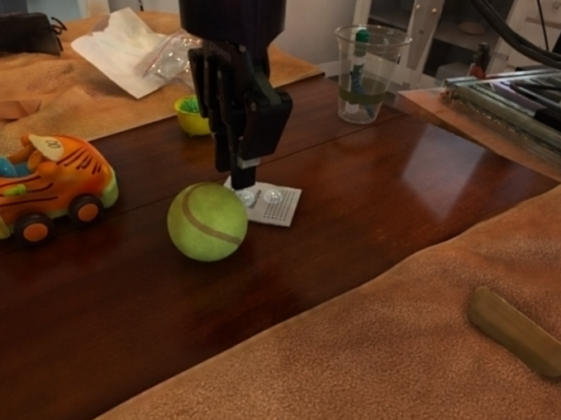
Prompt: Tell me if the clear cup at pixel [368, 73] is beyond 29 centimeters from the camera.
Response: Yes.

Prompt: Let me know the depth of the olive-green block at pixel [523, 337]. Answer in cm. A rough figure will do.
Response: ~26 centimeters.

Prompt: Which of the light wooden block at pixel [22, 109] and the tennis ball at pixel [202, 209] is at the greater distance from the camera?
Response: The light wooden block.

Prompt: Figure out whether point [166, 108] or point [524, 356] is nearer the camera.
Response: Point [524, 356].

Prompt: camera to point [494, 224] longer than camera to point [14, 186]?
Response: Yes.

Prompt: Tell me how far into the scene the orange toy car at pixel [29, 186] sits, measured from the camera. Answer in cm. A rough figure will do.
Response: ~32 centimeters.

